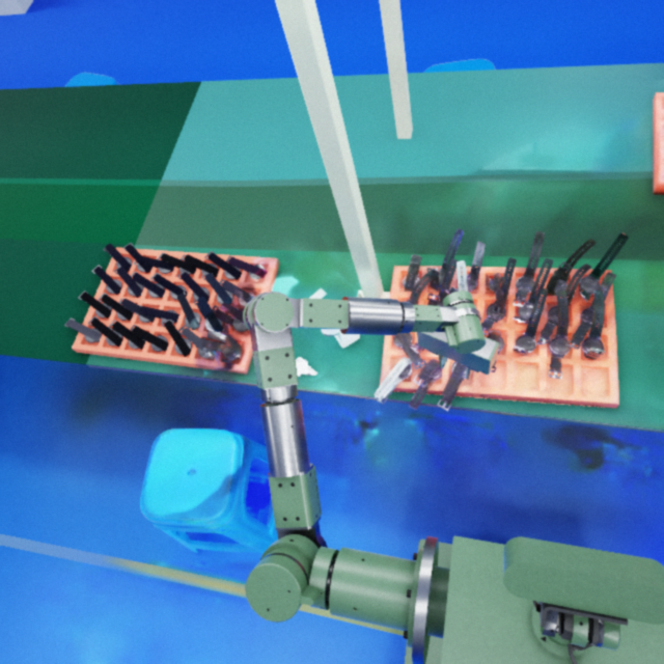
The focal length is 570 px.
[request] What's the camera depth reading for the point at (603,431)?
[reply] 1.91 m
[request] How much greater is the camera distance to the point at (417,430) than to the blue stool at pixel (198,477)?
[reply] 0.41 m
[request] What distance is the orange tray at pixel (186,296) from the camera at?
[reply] 1.53 m
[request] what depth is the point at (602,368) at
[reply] 1.22 m
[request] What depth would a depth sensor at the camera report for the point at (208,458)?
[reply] 1.66 m
